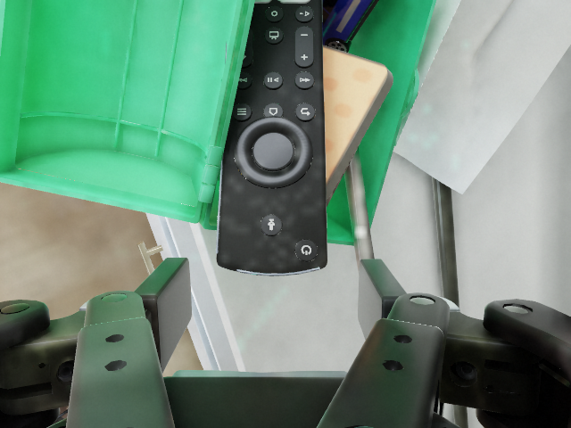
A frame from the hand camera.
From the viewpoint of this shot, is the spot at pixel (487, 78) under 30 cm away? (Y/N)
Y
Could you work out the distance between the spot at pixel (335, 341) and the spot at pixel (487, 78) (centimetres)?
19.0 cm
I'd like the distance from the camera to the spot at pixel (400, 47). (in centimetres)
18.9 cm
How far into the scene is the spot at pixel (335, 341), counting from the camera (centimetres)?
29.5 cm
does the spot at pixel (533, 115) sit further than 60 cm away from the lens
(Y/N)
N
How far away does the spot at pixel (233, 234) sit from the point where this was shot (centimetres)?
15.3 cm
